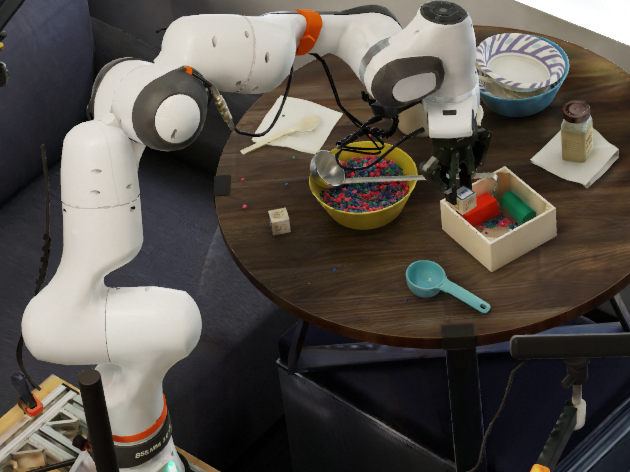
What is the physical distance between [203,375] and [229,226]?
0.82 metres

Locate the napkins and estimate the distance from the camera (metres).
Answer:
(594,170), 3.972 metres

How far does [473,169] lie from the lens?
12.356ft

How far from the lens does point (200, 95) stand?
3.35 metres

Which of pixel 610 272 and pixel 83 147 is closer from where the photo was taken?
pixel 83 147

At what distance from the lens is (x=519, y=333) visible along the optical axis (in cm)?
376.3

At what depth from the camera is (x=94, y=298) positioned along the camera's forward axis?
3433 millimetres

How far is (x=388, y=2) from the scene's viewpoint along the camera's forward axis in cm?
493.6

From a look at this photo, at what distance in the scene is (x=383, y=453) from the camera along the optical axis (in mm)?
4337

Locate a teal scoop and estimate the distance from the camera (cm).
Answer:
(429, 283), 383.5 cm

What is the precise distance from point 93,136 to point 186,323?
0.30m

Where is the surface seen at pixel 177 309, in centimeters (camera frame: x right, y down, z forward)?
(-19.4, 10.4, 343.7)

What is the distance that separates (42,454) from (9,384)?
967mm

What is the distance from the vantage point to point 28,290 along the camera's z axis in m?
4.93

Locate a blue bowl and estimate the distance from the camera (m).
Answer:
(530, 108), 4.080 m

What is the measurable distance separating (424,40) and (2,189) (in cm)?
176.7

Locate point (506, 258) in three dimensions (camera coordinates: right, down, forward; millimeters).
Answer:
(303, 36, 3848)

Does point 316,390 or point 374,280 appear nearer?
point 374,280

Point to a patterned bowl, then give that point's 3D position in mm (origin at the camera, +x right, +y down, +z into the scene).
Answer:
[495,57], at (307, -304, 4146)

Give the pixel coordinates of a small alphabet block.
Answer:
(467,198)

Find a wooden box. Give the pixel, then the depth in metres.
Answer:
(490, 252), 3.817 metres

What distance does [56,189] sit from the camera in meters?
5.15
